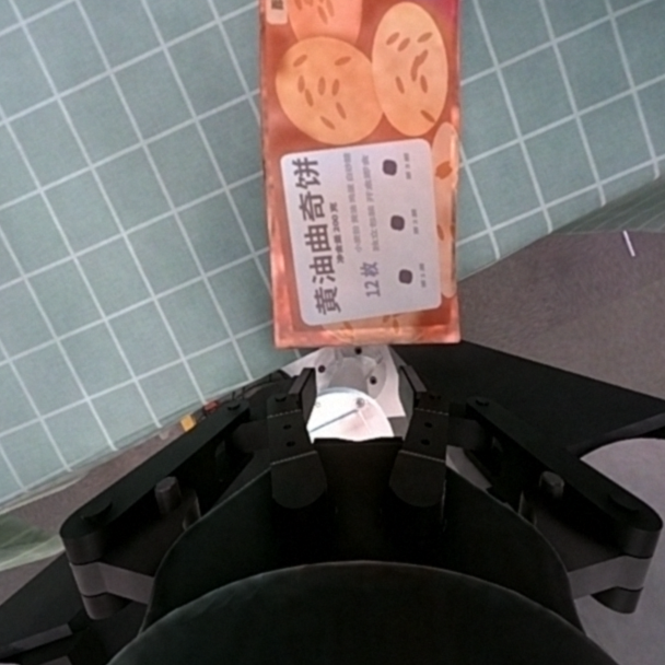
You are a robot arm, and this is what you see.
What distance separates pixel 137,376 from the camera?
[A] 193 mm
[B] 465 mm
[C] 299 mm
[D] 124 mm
[A] 193 mm
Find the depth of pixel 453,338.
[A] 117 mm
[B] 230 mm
[A] 117 mm
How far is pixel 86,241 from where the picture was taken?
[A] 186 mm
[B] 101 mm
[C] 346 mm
[A] 186 mm
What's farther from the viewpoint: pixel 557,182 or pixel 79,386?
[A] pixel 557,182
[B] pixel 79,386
[B] pixel 79,386
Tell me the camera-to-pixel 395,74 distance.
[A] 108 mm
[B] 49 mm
[A] 108 mm
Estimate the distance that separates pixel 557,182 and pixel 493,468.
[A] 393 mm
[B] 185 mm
[B] 185 mm
